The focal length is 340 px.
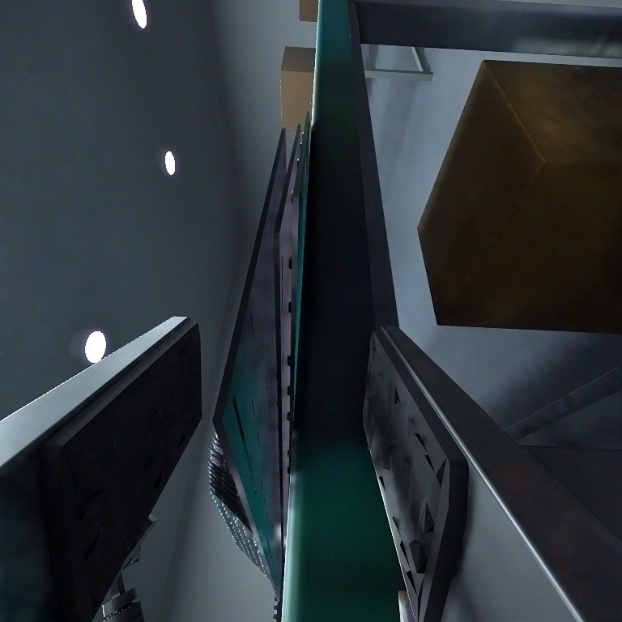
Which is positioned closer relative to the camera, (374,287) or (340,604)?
(340,604)

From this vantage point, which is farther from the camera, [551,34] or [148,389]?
[551,34]

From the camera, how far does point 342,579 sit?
2.87 inches

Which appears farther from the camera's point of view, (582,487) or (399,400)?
(582,487)

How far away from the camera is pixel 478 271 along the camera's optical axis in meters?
0.576

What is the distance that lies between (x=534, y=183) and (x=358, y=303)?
0.448 meters

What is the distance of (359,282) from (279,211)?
0.041 metres

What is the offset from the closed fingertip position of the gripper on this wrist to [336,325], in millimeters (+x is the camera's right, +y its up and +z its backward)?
(14, 10, -31)

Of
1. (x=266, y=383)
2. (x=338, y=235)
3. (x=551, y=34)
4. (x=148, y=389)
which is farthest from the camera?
(x=551, y=34)

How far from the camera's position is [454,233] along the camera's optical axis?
2.144 ft

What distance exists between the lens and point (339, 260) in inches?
4.90

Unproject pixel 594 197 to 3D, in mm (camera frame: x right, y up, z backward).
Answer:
(373, 150, -448)

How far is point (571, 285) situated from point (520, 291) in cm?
8.1

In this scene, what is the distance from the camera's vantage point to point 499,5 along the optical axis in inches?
21.29

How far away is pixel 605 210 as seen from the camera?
464 millimetres

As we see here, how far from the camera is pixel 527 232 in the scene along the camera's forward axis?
0.502m

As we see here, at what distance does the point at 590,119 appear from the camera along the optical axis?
1.549 ft

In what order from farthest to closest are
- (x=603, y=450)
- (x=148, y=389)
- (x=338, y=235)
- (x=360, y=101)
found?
1. (x=360, y=101)
2. (x=603, y=450)
3. (x=338, y=235)
4. (x=148, y=389)

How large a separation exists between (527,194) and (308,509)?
19.95 inches

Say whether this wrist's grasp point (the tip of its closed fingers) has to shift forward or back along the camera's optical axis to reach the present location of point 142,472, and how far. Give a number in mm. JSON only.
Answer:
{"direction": "back", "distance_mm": 28}

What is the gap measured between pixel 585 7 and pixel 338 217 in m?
0.751

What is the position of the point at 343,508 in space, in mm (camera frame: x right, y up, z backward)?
(8, -47, -80)

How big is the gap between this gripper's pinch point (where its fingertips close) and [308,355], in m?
0.025

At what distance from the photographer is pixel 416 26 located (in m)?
0.547

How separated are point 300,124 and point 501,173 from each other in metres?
0.445

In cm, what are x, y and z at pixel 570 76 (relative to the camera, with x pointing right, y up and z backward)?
(41.9, 37.9, -55.0)

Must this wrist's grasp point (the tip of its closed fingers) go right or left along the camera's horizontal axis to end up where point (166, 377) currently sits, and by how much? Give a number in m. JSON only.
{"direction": "left", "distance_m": 0.018}
